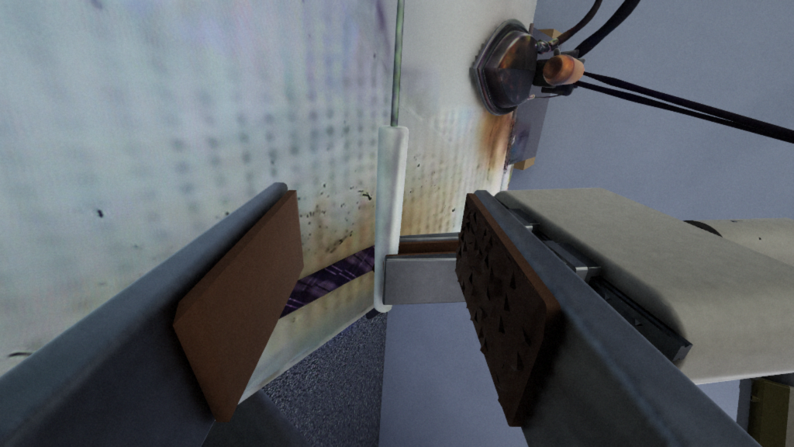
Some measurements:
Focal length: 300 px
pixel (67, 271) distance (gripper tips) (cm): 23.4
pixel (511, 203) sideways distance from gripper (cm): 8.5 to the right
left/right shift for pixel (431, 13) (cm): 5.6 to the right
Image-frame vertical shift to point the gripper at pixel (431, 13): up
